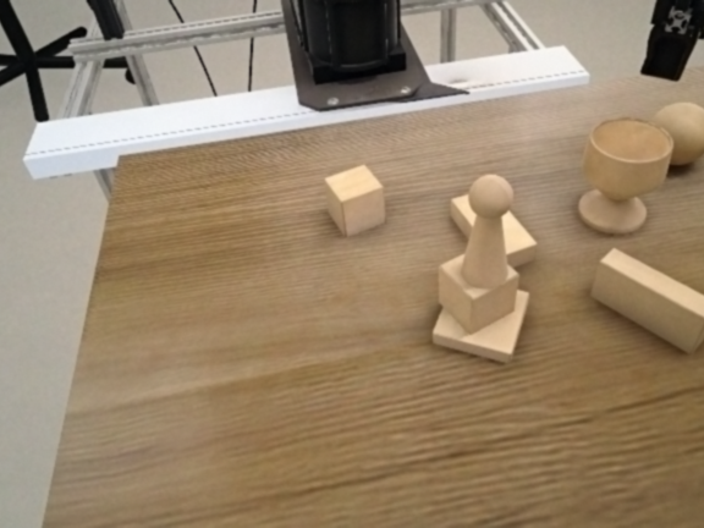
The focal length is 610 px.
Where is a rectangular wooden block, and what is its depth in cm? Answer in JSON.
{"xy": [659, 315], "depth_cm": 32.2}
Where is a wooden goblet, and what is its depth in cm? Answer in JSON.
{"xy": [636, 166], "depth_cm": 34.8}
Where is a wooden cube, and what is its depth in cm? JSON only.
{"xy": [454, 291], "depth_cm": 32.3}
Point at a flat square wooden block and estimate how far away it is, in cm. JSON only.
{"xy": [490, 336], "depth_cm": 32.7}
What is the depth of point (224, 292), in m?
0.38
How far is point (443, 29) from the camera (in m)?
0.96
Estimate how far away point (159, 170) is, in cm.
47.3
